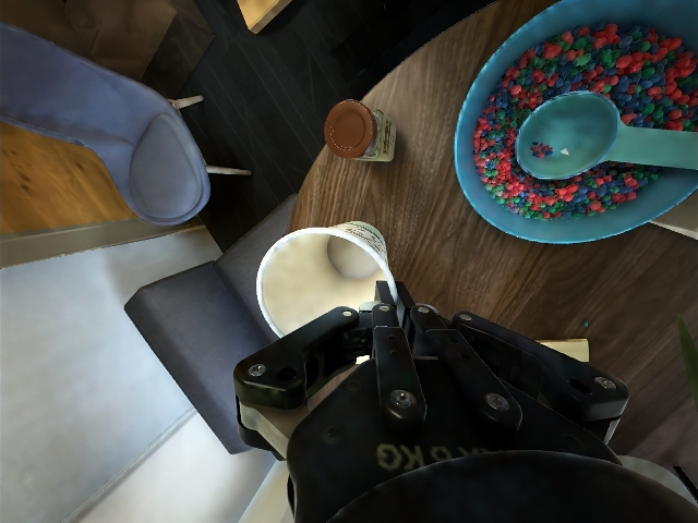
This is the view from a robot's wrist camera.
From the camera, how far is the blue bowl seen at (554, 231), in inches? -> About 8.9 in
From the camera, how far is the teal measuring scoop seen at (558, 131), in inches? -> About 8.5 in
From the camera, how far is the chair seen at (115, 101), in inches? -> About 47.2 in
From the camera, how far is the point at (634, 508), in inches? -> About 1.2 in
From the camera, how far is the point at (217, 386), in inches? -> About 45.6 in
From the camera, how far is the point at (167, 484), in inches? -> About 43.8 in
